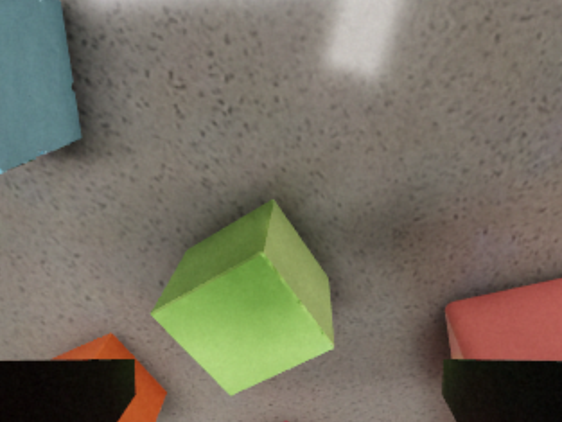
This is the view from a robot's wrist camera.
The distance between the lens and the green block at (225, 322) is 16.0cm.
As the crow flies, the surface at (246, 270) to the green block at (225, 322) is 2.7cm.
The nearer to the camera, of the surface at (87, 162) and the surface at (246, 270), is the surface at (246, 270).
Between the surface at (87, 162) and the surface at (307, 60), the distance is 11.4cm.
